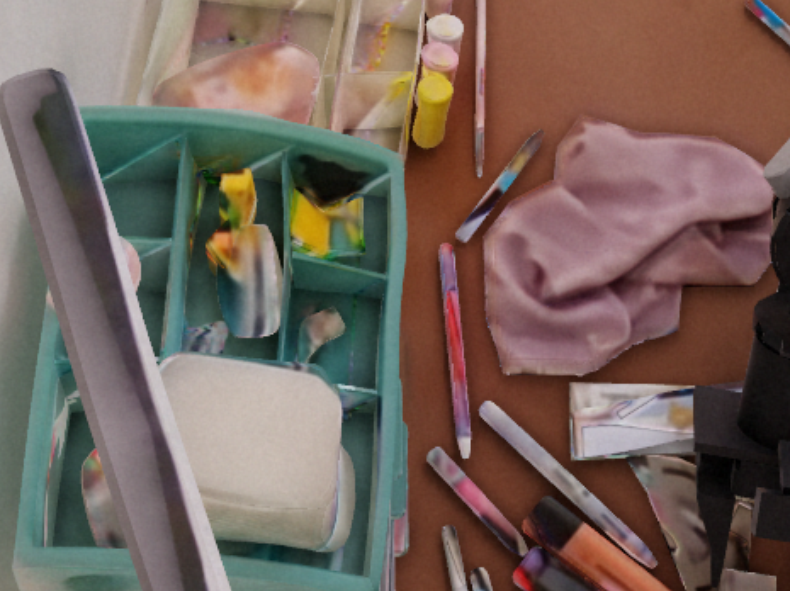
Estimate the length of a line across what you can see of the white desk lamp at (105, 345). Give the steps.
Real size ≈ 3.2 cm
Edge pixels: (68, 357), (147, 332)
Size in pixels = √((147 − 68)² + (357 − 332)²) = 83 px
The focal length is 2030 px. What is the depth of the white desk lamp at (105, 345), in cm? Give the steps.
Distance from the camera = focal length × real size / size in pixels = 2030 × 3.2 / 83 = 78.3 cm
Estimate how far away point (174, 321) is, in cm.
97.3
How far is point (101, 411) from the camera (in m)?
0.786
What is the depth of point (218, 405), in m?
0.906
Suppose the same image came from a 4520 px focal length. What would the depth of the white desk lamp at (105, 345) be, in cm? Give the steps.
Distance from the camera = focal length × real size / size in pixels = 4520 × 3.2 / 83 = 174.3 cm
